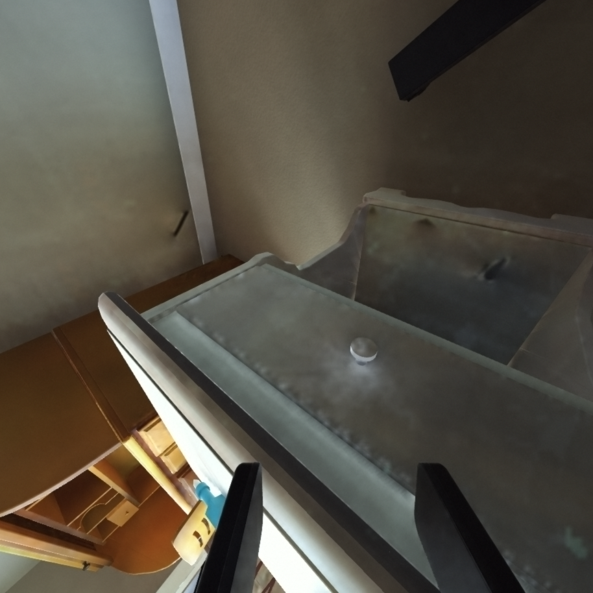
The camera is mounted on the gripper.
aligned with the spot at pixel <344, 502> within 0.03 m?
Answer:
No
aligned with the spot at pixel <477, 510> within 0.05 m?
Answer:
No
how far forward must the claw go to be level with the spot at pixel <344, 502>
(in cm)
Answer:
Around 3.5 cm
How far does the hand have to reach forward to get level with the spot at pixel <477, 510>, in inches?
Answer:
Around 2.0 in
